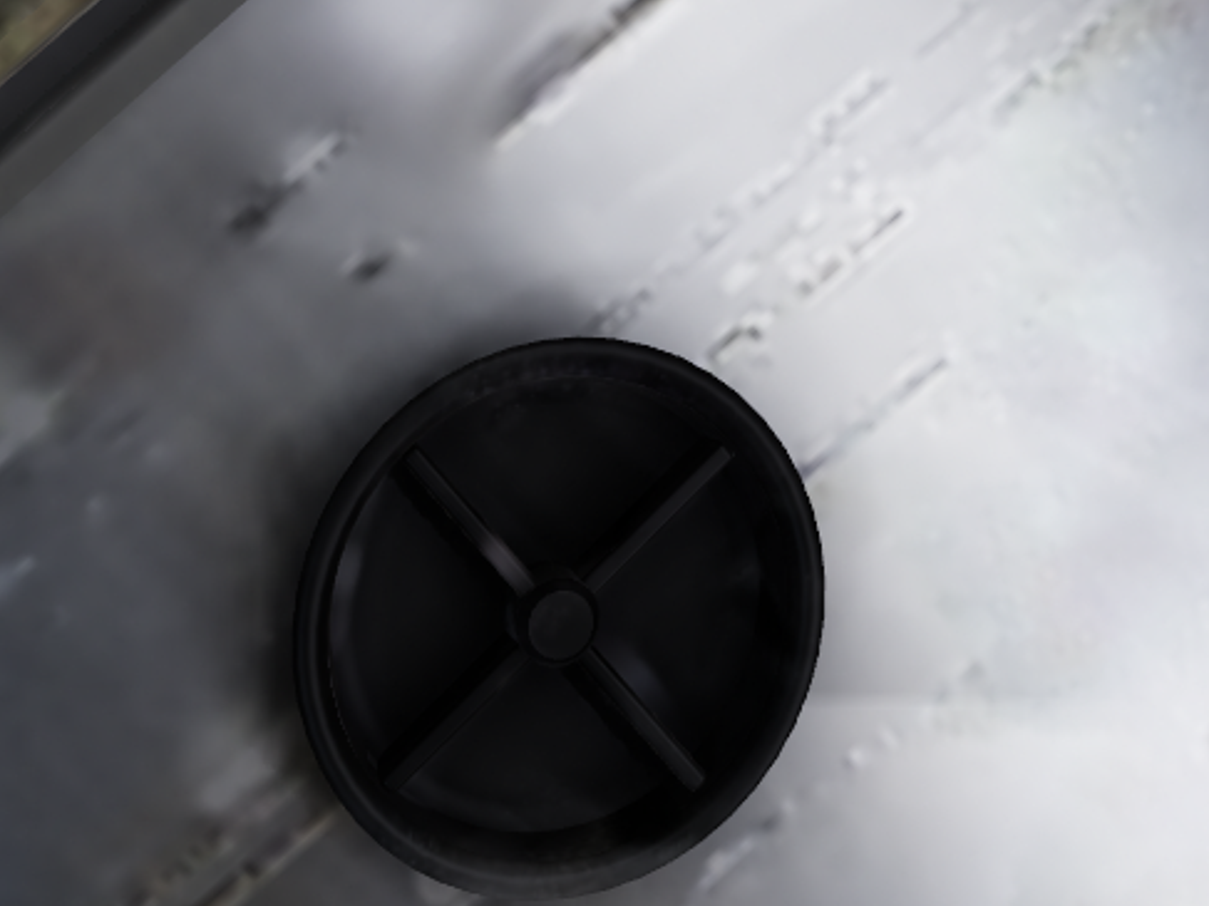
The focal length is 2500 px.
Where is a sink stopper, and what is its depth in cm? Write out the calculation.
Location: (609, 537)
Edges: (558, 337), (558, 897)
Apparent size = 897 - 337 = 560 px
Real size ≈ 9.0 cm
Distance = focal length × real size / apparent size = 2500 × 9.0 / 560 = 40.2 cm
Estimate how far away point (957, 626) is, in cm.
42.9
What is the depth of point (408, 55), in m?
0.406
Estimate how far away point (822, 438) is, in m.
0.422
